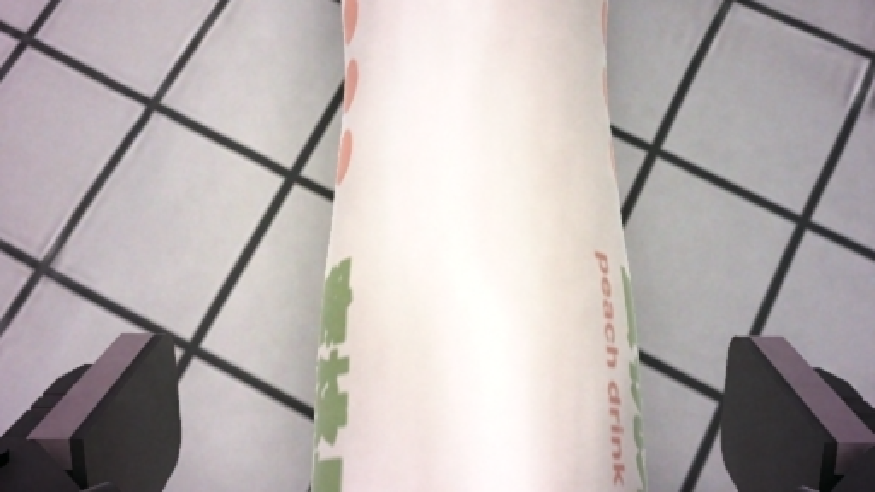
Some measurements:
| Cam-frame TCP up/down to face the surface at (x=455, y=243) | up |
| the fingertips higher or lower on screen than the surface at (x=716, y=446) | higher |
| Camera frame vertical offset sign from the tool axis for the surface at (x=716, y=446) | down |
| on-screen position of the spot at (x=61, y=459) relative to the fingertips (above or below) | below |
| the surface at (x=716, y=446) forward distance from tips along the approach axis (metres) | 0.042 |
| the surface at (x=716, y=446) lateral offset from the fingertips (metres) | 0.057 right |
